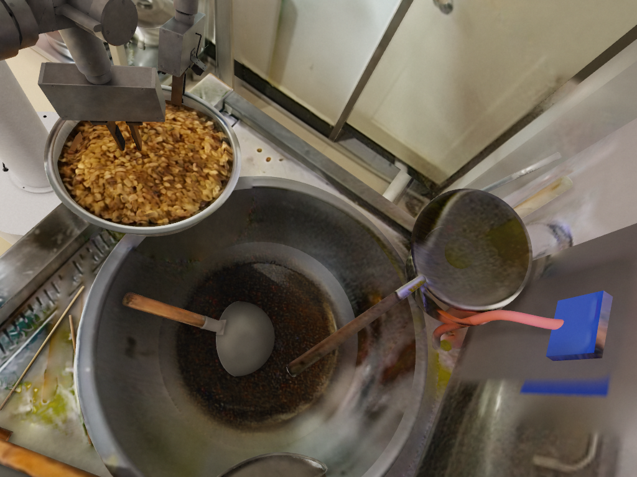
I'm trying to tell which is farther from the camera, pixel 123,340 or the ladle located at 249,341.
The ladle located at 249,341, I'd say.
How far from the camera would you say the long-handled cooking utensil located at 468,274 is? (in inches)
It's about 38.7 inches away.
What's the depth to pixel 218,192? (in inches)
About 32.0 inches.
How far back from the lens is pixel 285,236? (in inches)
About 42.3 inches from the camera.
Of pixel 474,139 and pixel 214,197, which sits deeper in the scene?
Pixel 474,139 is further.
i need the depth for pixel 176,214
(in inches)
Around 30.1 inches.
